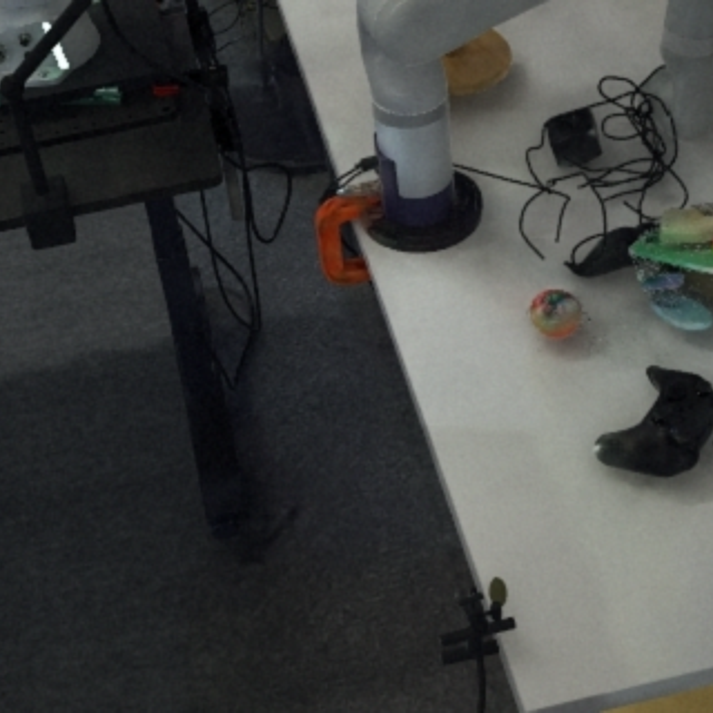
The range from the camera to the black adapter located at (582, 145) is 2.28 meters.
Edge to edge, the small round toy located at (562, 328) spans 0.06 meters.
